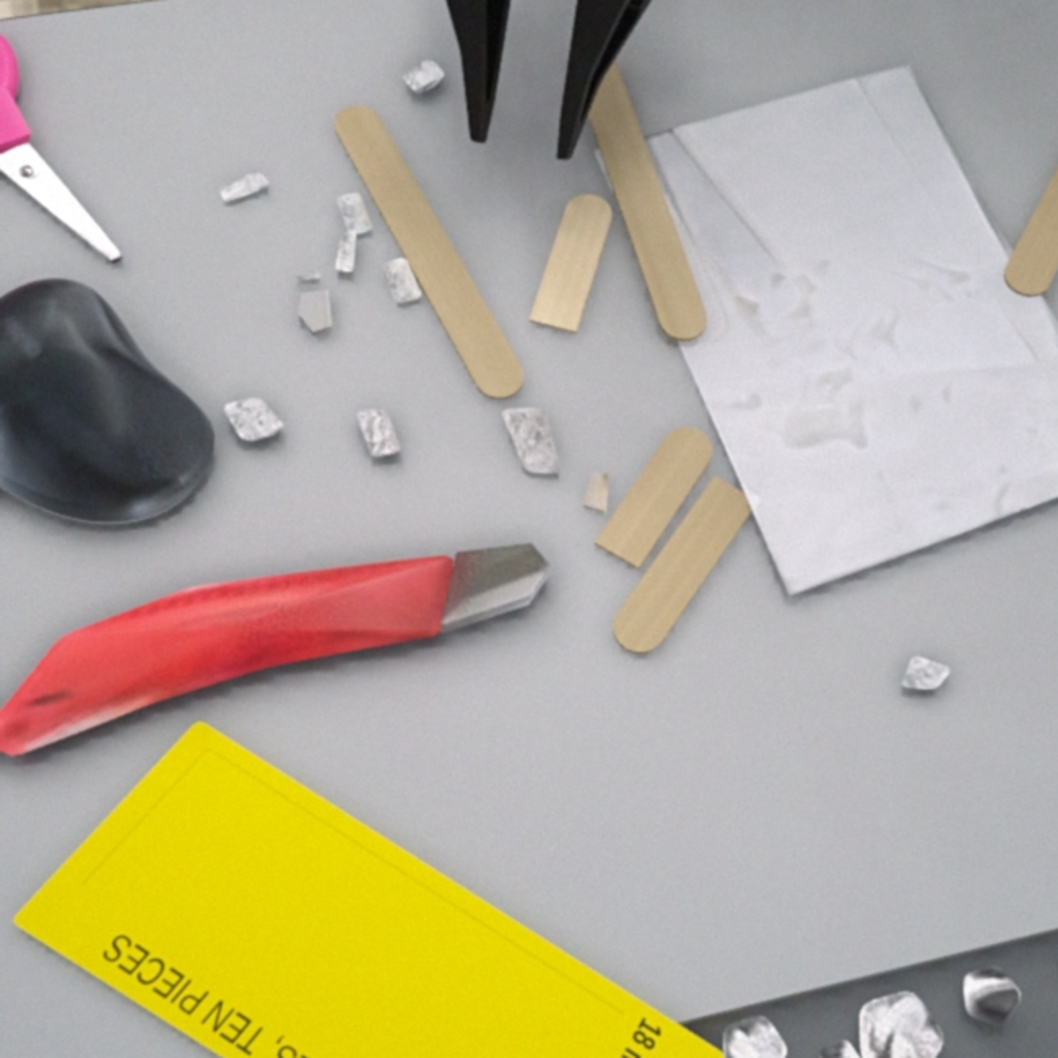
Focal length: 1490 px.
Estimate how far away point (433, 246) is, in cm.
59.0
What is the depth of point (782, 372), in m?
0.578
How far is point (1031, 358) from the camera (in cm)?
58.6
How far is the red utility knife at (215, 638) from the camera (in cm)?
50.0
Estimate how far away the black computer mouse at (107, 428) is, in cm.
56.2
